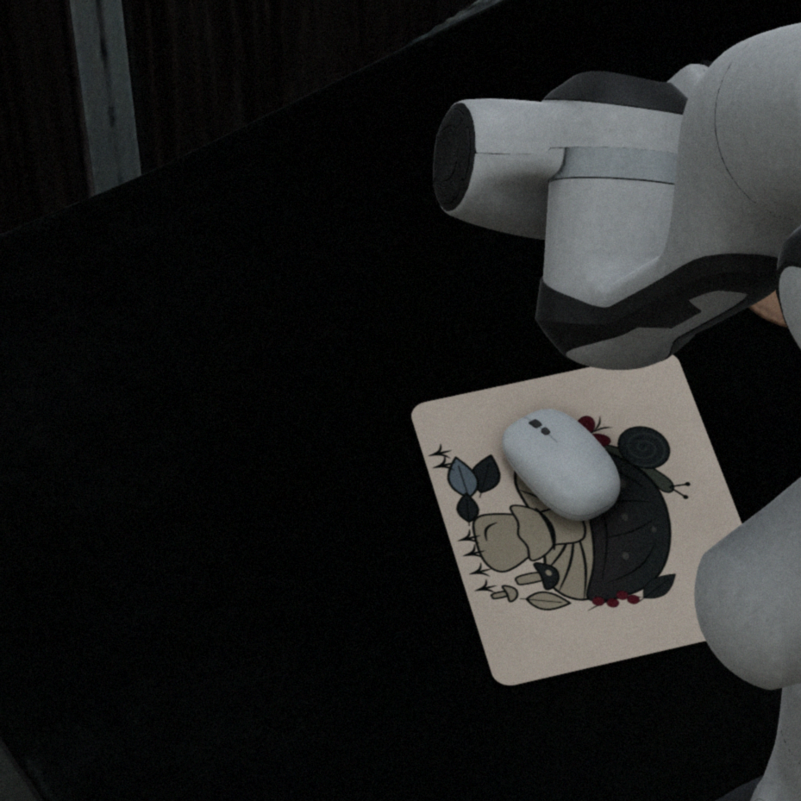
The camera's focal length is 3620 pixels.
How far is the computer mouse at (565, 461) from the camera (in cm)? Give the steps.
Actual size: about 6.0 cm
Endpoints: (532, 491), (593, 436)
Size in the image = sqrt((593 - 532)^2 + (491 - 436)^2) = 82 px
Distance = focal length * actual size / size in the image = 3620 * 6.0 / 82 = 264.9 cm
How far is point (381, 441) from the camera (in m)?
2.68
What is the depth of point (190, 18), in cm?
348.5
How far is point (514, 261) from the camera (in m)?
2.79
